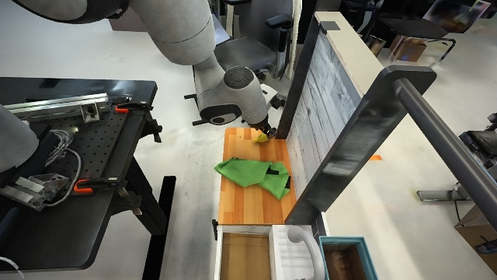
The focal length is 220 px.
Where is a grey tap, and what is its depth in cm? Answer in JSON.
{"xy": [316, 254], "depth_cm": 39.5}
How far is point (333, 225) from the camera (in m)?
1.23
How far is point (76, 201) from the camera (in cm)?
48.5
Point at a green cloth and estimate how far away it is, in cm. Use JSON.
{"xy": [234, 171], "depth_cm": 73.1}
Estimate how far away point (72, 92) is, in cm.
72.6
